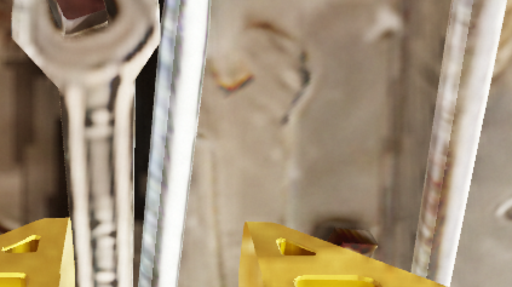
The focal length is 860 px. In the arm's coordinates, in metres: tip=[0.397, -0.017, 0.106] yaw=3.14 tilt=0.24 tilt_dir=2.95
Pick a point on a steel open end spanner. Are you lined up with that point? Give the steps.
Steel open end spanner: pixel (91, 68)
Where the gripper would land: (124, 162)
Offset right in the picture ≈ -0.007 m
Offset up in the picture ≈ 0.029 m
Picture right, in the arm's axes = (cos(yaw), sin(yaw)) = (cos(3.14), sin(3.14)) = (-1.000, 0.002)
Picture up, in the arm's axes = (-sin(yaw), cos(yaw)) = (-0.002, -1.000)
Move = offset right × picture right + offset up × picture up = -0.007 × (-1.000, 0.002) + 0.029 × (-0.002, -1.000) = (0.007, -0.029) m
New position = tip + move = (0.397, -0.017) + (0.007, -0.029) = (0.404, -0.046) m
Distance to move = √(0.007² + (-0.029)²) = 0.030 m
Lined up (within 0.02 m)? 0.030 ≥ 0.02, so no
